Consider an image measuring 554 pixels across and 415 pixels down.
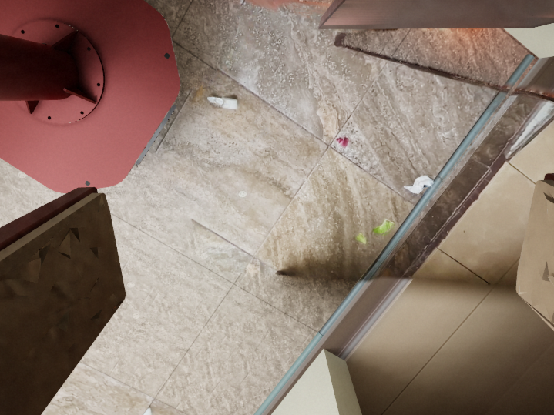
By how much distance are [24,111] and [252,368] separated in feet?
3.842

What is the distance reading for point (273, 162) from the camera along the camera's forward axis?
1.330 meters

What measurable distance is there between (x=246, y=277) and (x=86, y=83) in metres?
0.811

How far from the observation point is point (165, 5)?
3.907 ft

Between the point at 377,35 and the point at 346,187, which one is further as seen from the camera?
the point at 346,187

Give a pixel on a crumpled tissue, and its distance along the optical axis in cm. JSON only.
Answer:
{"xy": [424, 181], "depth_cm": 133.5}

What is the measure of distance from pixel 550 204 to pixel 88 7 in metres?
1.156

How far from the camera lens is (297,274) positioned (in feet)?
4.742

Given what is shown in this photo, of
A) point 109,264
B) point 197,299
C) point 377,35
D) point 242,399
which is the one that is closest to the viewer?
point 109,264

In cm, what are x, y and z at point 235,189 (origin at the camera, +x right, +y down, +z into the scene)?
(-14.2, -6.3, 135.1)

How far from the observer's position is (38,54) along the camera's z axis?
0.842 metres

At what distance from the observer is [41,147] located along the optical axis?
1.064m

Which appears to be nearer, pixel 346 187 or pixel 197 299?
pixel 346 187

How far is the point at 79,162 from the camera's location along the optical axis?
1078 mm

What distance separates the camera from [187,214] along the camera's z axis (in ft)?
4.496

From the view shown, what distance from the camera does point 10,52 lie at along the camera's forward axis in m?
0.742

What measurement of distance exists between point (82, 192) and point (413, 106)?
4.449ft

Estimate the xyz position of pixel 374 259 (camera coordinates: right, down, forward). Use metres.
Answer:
(0.355, 0.189, 1.438)
